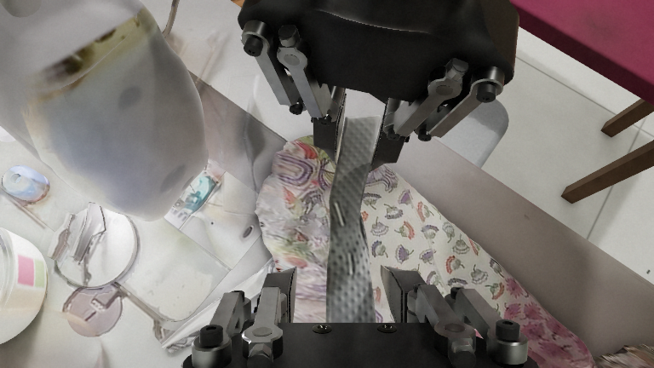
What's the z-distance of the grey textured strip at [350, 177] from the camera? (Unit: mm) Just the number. 252
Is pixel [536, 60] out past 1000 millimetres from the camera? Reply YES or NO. YES.
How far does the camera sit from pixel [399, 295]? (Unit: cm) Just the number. 17.9
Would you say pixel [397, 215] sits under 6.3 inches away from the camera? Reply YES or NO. NO.
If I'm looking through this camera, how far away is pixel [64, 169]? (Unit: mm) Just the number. 186
